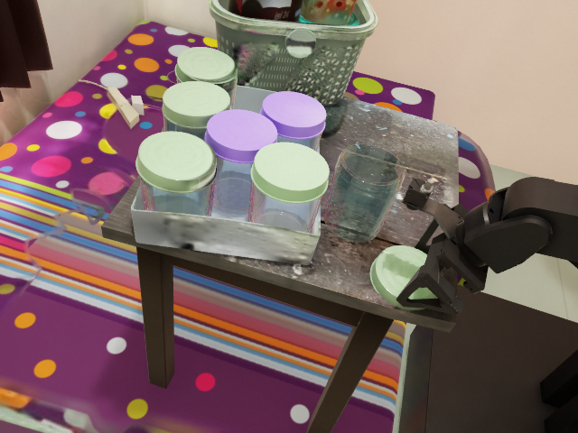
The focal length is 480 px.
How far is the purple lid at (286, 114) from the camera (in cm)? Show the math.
Physical span ≈ 9.3 cm
Edges: (260, 110), (325, 120)
Apparent span = √((325 − 260)² + (120 − 110)²) = 66 px
Depth = focal length × physical span / apparent span = 480 × 9.3 / 66 = 67.6 cm
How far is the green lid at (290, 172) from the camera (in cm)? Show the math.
Physical span ≈ 9.3 cm
Edges: (251, 168), (327, 177)
Apparent span = √((327 − 251)² + (177 − 168)²) = 77 px
Depth = focal length × physical span / apparent span = 480 × 9.3 / 77 = 58.0 cm
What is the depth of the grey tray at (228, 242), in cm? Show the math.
Physical span ≈ 23.2 cm
Edges: (132, 215), (319, 235)
Apparent span = √((319 − 132)² + (235 − 215)²) = 188 px
Depth = focal length × physical span / apparent span = 480 × 23.2 / 188 = 59.2 cm
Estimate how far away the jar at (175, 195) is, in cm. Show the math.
Physical span ≈ 8.8 cm
Edges: (142, 195), (214, 196)
Apparent span = √((214 − 142)² + (196 − 195)²) = 72 px
Depth = focal length × physical span / apparent span = 480 × 8.8 / 72 = 58.7 cm
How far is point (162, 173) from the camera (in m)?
0.547
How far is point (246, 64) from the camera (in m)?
0.840
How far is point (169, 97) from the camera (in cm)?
66.2
